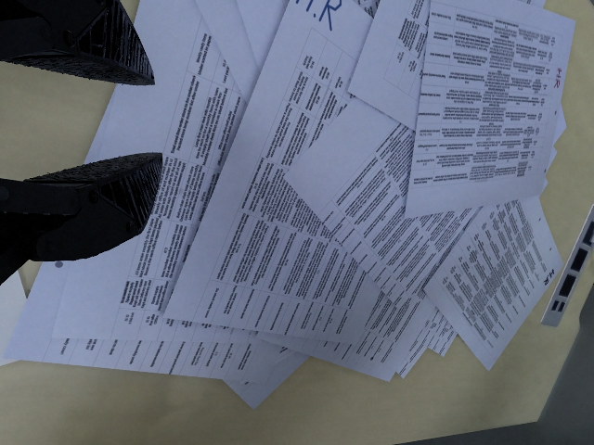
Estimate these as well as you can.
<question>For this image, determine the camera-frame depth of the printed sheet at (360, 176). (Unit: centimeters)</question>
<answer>Roughly 34.1 cm.</answer>
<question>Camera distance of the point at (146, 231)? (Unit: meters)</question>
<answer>Roughly 0.271 m.</answer>
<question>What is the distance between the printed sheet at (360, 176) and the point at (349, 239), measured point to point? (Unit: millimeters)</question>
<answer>Roughly 58 mm.</answer>
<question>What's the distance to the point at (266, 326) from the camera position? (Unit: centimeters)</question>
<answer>Roughly 33.8 cm.</answer>
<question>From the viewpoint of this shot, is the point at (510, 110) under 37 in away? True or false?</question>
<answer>True.</answer>
